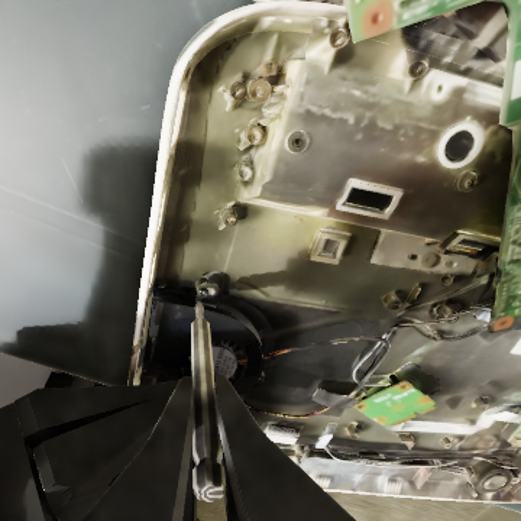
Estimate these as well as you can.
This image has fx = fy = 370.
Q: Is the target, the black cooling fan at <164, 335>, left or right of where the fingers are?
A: left
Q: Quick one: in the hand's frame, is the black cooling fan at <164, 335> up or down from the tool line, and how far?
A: 1.1 cm down
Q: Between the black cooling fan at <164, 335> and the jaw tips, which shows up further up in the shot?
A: the black cooling fan at <164, 335>
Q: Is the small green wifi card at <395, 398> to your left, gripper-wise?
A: no
